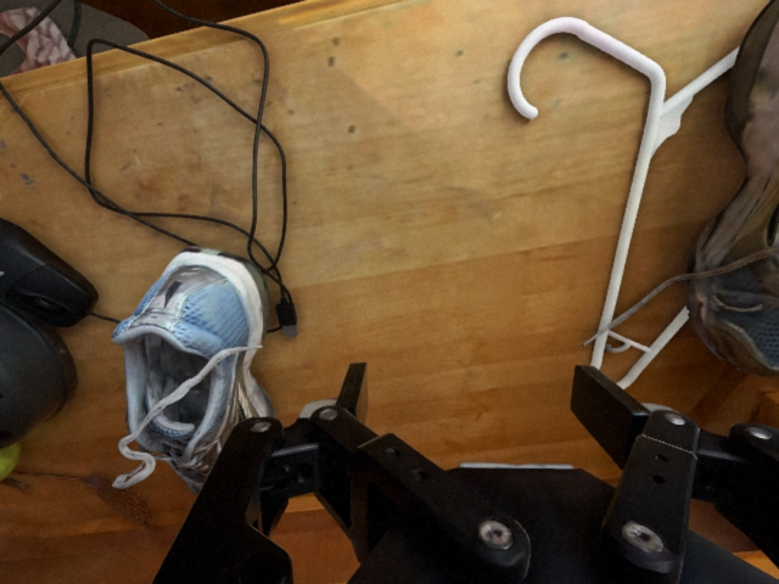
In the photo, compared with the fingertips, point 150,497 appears lower.
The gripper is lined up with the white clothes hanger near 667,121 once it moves 0.154 meters right and 0.131 meters up.
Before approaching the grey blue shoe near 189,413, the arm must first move 0.237 meters left and 0.126 meters down.
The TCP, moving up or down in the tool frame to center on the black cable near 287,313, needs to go 0.017 meters down.
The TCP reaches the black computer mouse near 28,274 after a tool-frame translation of 0.324 meters left, 0.021 meters up and 0.121 meters forward.
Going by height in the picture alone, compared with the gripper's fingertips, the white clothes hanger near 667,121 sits higher.
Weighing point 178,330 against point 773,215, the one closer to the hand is point 178,330.
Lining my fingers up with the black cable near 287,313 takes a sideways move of 0.127 meters left.
